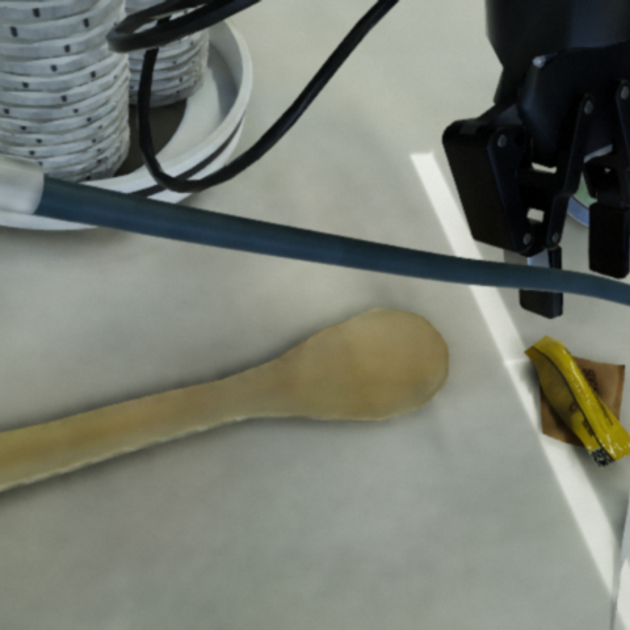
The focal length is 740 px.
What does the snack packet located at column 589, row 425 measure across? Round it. 1 inch
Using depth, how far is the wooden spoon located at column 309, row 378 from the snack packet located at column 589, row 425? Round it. 6 inches
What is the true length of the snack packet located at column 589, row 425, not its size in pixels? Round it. 3 inches
